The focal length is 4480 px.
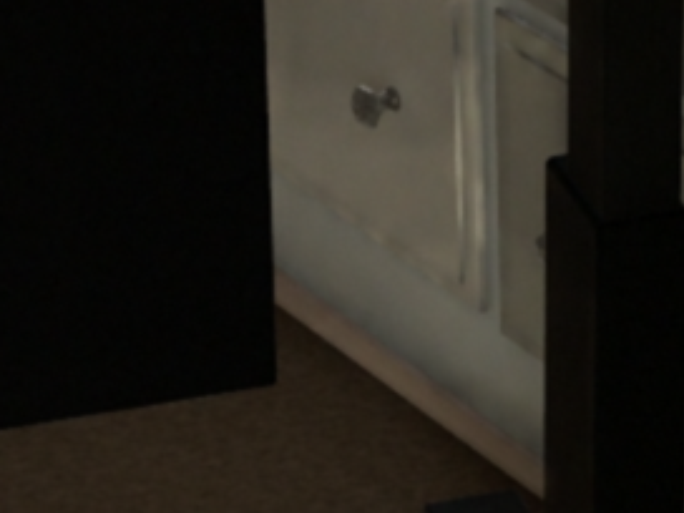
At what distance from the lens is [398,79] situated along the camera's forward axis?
336.8cm

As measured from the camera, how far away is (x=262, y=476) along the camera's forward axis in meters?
3.396

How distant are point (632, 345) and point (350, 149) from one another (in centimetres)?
74.3

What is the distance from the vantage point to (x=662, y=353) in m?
2.763

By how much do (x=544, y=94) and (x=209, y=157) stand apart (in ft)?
2.358

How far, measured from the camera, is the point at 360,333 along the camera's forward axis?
11.626 feet

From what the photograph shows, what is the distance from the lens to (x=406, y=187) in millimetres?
3405

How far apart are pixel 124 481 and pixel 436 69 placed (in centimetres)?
39.7

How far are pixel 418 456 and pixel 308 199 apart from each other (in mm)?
267

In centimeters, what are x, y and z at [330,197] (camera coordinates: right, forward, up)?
(-0.9, 352.4, 4.6)

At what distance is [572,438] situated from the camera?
282.8 centimetres

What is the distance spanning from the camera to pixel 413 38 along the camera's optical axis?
10.930ft

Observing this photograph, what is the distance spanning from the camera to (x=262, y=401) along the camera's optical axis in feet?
11.481

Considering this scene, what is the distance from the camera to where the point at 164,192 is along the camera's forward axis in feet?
8.212

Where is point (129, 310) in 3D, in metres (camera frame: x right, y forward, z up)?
(-0.120, 2.530, -0.031)

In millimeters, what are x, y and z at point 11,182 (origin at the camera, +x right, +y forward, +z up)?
(-182, 2473, 41)
